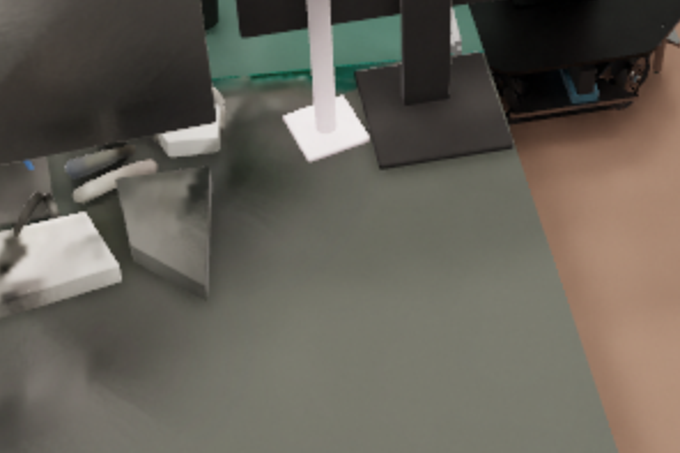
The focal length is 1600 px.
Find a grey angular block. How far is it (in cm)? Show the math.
Pixel: (182, 215)
Edges: (128, 243), (209, 232)
Size in pixels = sqrt((209 - 128)**2 + (243 - 232)**2) = 82 px
True size ~ 11.2 cm
Depth = focal length * true size / size in pixels = 1600 * 11.2 / 82 = 218.5 cm
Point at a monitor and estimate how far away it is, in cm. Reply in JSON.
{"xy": [21, 54], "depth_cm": 208.3}
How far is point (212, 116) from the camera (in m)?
2.244
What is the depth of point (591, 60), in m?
3.124
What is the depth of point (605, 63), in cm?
328.8
